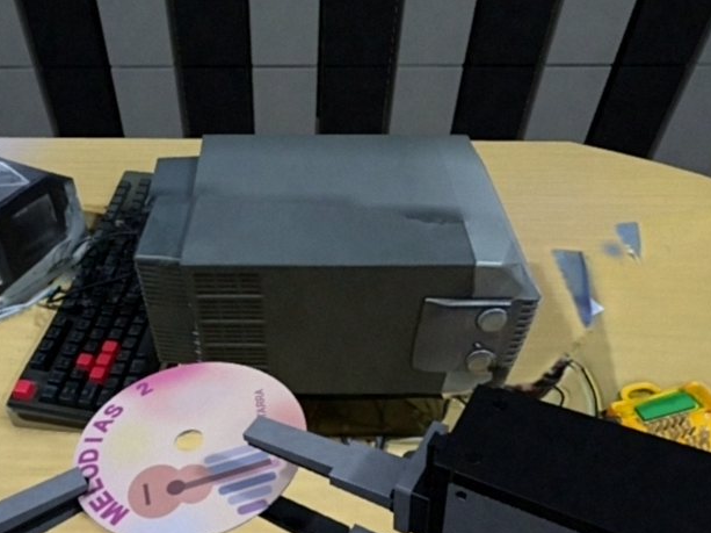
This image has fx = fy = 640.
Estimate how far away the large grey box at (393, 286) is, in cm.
51.2
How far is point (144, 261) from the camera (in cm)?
52.6
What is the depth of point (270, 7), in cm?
184.2
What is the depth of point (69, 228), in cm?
80.6
